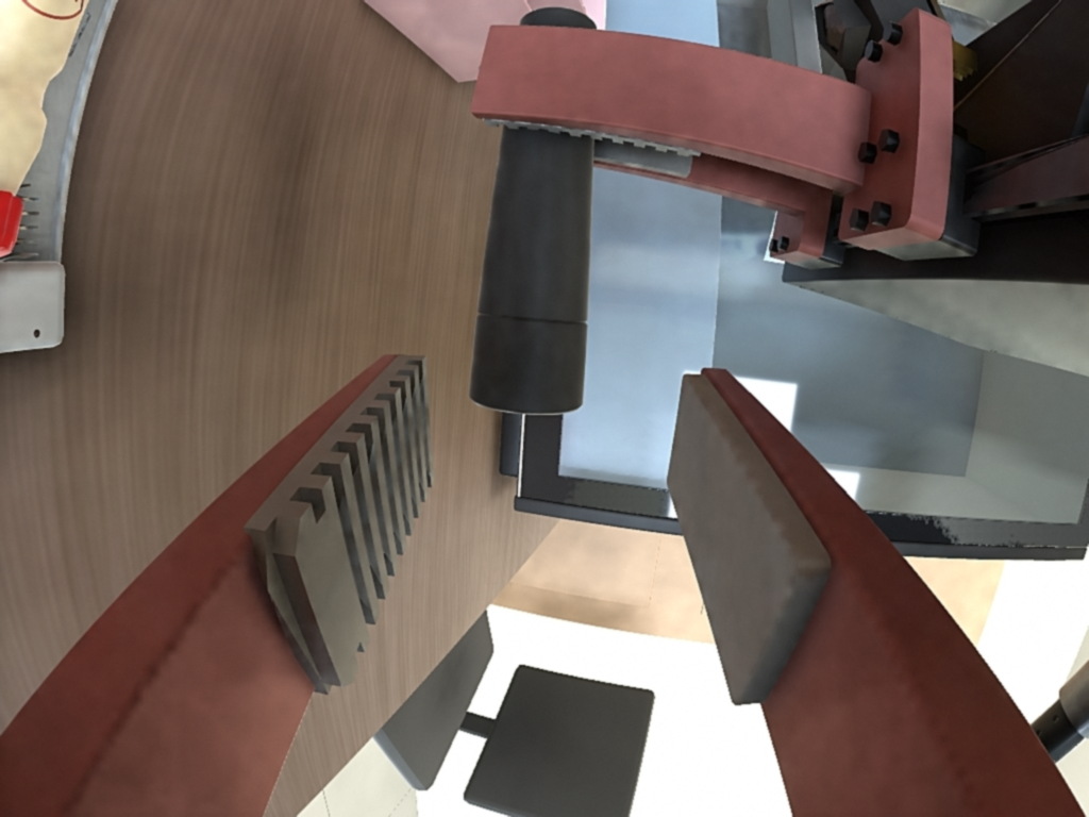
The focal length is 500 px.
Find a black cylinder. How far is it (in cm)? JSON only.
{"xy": [526, 219], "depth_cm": 8.7}
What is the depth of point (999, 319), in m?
0.071
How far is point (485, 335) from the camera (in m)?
0.093
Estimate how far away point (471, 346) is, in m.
0.250
